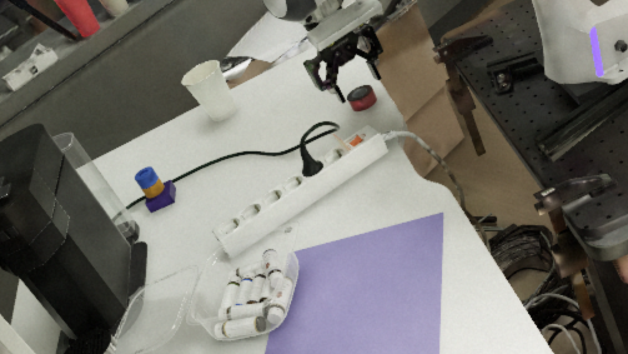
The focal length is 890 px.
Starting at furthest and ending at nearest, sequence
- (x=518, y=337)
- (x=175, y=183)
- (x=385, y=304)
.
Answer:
1. (x=175, y=183)
2. (x=385, y=304)
3. (x=518, y=337)

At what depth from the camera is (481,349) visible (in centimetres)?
107.5

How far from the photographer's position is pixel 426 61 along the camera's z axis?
262.7 cm

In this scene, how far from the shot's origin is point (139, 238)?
1.654 metres

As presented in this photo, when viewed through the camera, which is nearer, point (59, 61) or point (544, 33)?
point (544, 33)

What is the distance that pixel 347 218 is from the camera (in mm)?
1414

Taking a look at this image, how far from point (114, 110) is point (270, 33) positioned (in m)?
0.522

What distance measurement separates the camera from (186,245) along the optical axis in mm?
1560

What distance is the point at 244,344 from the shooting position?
4.191ft

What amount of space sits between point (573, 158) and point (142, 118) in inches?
68.40

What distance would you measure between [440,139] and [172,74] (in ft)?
2.785

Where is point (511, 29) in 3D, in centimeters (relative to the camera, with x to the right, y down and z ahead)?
(35.2, -26.3, 158.9)

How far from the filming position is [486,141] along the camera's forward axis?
275.1 cm

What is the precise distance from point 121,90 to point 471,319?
1.778 m

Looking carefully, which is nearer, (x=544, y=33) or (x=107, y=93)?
(x=544, y=33)

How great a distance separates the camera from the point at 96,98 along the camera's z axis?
262.3cm

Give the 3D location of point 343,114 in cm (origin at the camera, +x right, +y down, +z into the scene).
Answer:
(5.7, -11.8, 168.9)
